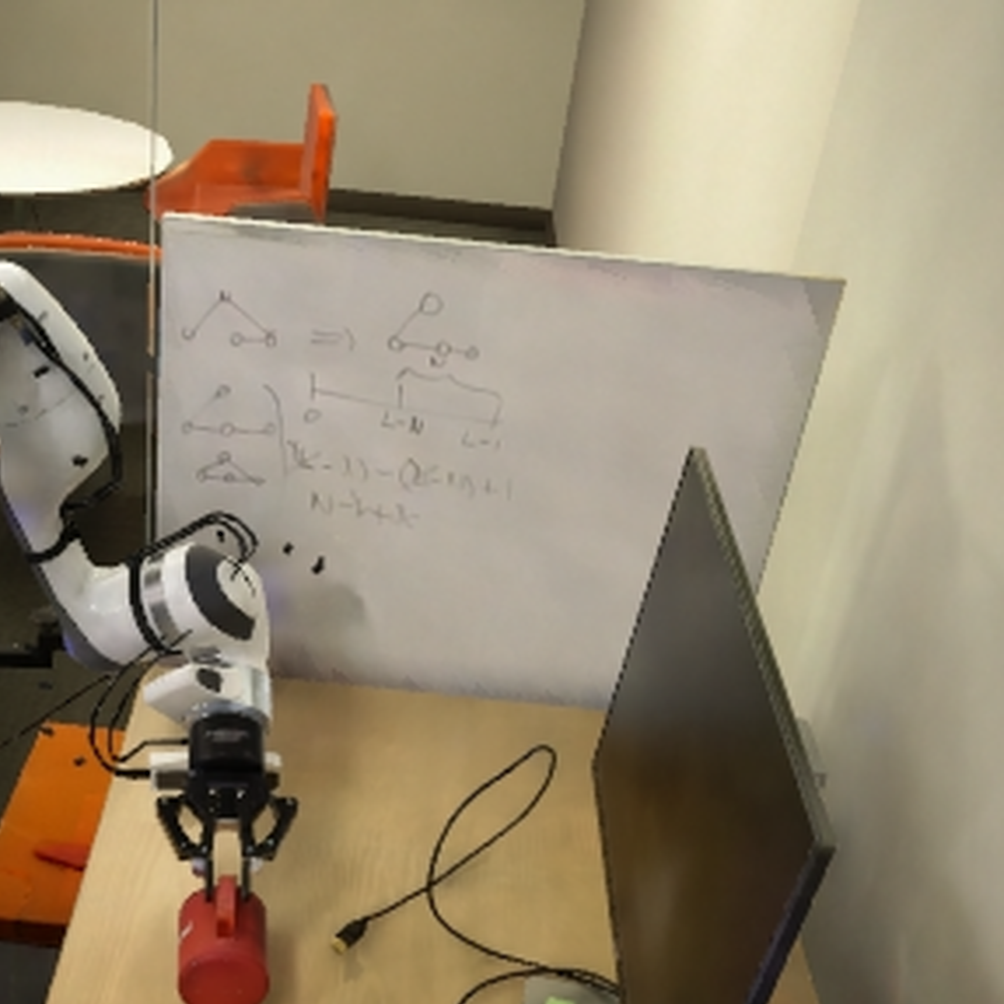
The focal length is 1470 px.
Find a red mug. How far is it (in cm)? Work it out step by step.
Location: (229, 942)
Opposite edges: (179, 946), (269, 946)
Size in the image = 269 - 179 = 90 px
True size ≈ 8.2 cm
Depth = focal length * true size / size in the image = 1470 * 8.2 / 90 = 133.9 cm
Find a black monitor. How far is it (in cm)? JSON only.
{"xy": [711, 809], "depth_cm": 102.3}
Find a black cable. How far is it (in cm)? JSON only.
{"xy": [344, 935], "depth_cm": 144.5}
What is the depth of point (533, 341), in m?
1.617
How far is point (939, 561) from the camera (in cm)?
149.6
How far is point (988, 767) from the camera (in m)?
1.329
